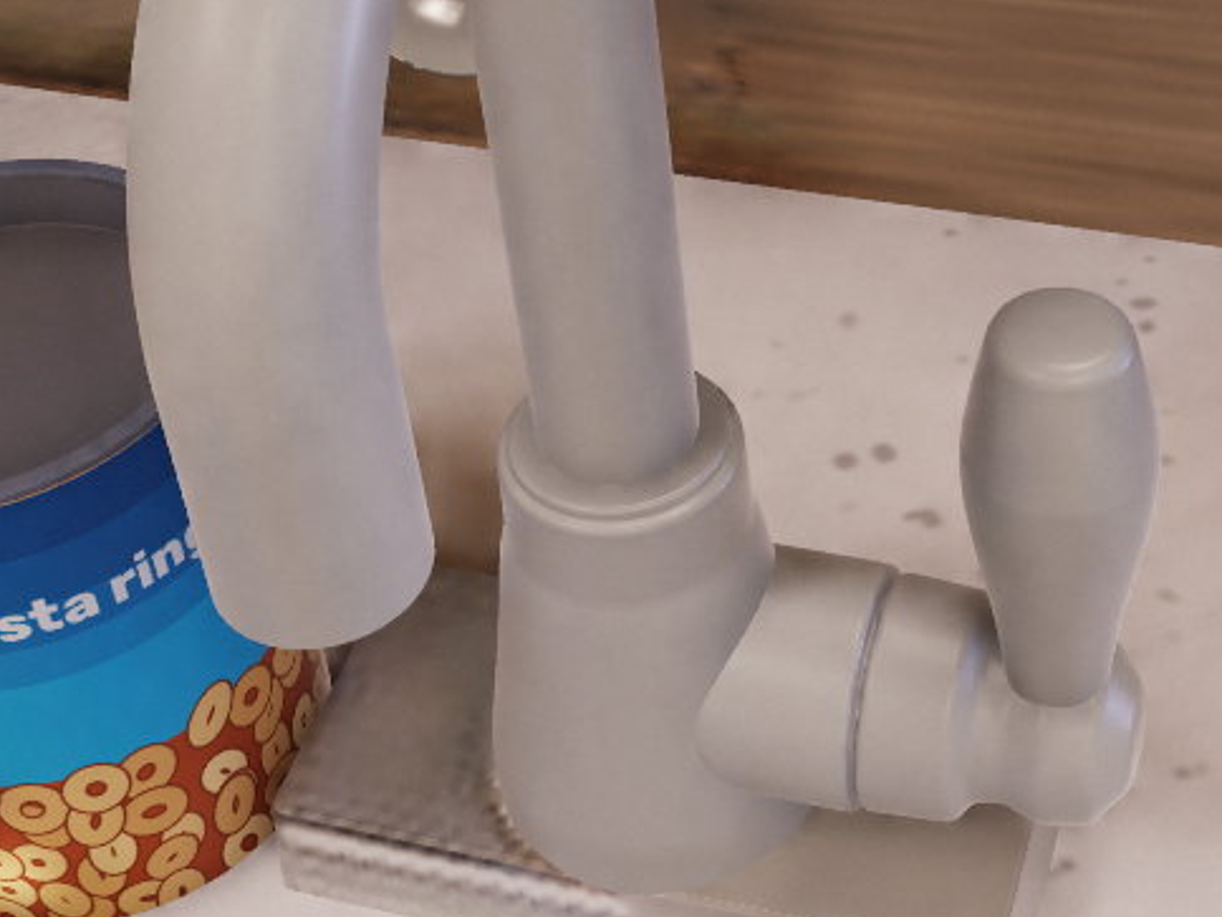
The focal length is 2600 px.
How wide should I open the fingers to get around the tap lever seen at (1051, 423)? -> roughly 2.1 cm
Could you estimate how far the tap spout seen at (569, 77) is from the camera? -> roughly 26.0 cm
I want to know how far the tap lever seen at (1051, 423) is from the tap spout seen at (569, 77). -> roughly 6.2 cm
